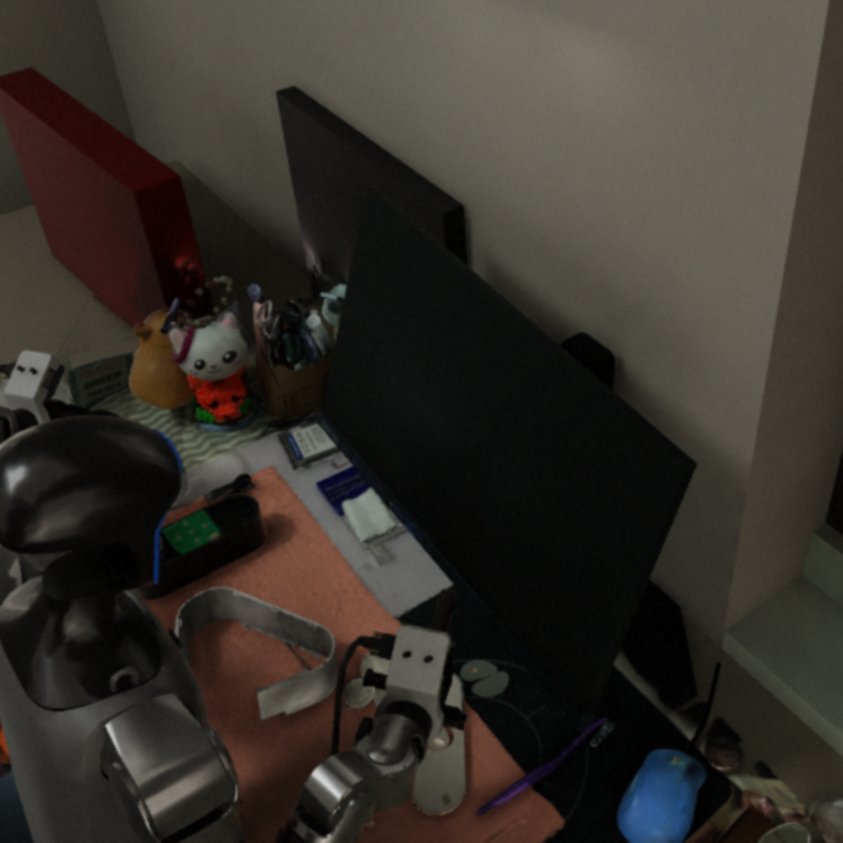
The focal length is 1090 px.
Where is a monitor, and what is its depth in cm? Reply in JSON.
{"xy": [498, 517], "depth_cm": 114.7}
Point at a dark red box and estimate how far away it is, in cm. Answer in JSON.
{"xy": [100, 236], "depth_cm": 167.3}
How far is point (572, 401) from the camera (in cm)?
103.2
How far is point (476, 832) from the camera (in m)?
1.143
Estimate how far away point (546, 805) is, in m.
1.166
